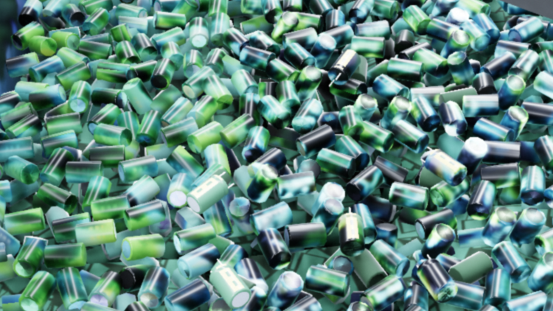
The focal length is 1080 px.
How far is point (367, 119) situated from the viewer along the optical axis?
0.412 meters

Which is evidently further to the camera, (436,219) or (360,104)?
(360,104)

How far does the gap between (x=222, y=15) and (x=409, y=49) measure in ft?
0.280

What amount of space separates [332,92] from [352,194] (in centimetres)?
5.5

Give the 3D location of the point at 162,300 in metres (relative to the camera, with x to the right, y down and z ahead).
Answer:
(-0.037, 0.047, 0.349)

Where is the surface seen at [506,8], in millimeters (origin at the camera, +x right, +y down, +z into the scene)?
(97, -62, 460)

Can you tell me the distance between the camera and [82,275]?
0.361 metres

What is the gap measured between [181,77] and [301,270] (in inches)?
4.64

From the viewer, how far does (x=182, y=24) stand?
476 mm

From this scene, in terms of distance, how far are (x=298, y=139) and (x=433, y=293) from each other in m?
0.088

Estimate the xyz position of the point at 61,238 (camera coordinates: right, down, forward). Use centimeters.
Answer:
(-7.5, 2.9, 37.5)

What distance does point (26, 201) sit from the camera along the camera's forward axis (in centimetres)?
40.6

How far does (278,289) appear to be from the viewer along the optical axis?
1.129ft

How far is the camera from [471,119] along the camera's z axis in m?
0.419

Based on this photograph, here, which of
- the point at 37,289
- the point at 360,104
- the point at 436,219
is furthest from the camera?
the point at 360,104

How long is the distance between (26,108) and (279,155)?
4.24 inches

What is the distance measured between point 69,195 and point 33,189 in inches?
0.91

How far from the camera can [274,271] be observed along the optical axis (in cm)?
37.5

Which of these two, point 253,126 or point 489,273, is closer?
point 489,273

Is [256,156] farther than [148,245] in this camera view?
Yes

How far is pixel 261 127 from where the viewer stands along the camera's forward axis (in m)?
0.401

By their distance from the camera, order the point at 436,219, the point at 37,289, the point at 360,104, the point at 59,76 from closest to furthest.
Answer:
the point at 37,289 → the point at 436,219 → the point at 360,104 → the point at 59,76

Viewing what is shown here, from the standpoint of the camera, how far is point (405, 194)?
0.385 metres
